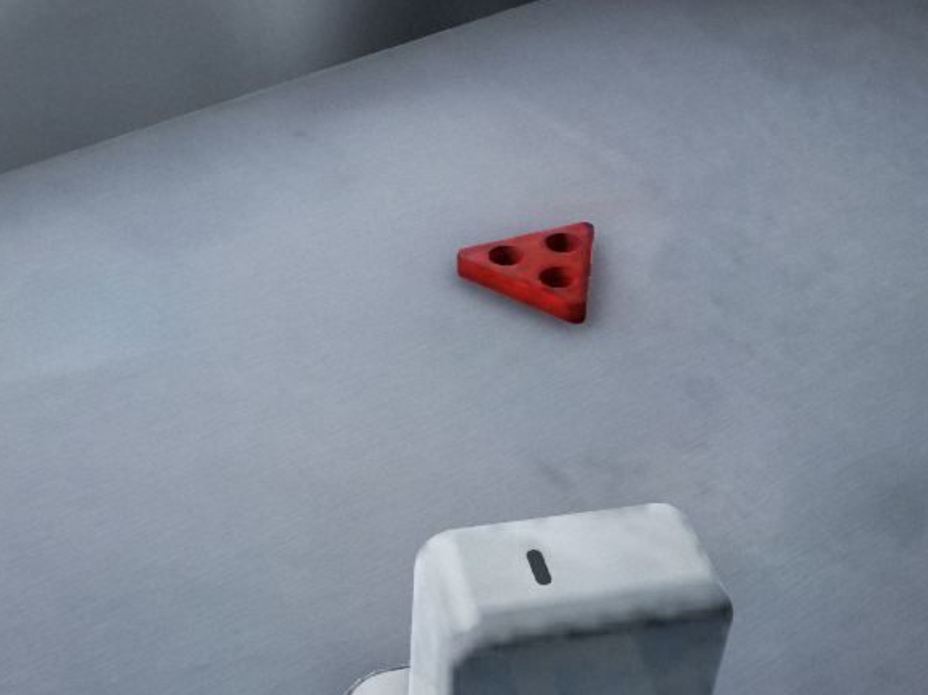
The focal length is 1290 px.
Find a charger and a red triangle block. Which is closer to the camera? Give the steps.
Charger: pixel (598, 612), depth: about 22.3 cm
Red triangle block: pixel (518, 262), depth: about 46.7 cm
Depths: 22.3 < 46.7
Closer: charger
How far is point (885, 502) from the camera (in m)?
0.376
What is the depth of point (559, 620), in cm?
22.1
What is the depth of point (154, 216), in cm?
49.6
